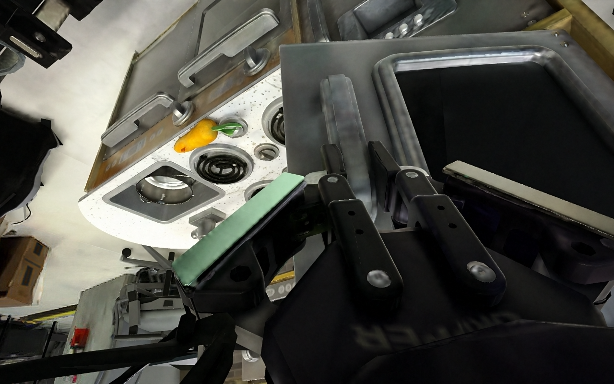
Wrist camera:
Q1. Along the gripper's pointing direction, how far is the fingertip plane from the oven knob at (252, 55) in centimetres? Number only.
A1. 41.4

Q2. What lateral correction lines the TCP up with the oven knob at (252, 55) in centimetres? Number only. Positive means left.
A2. 8.7

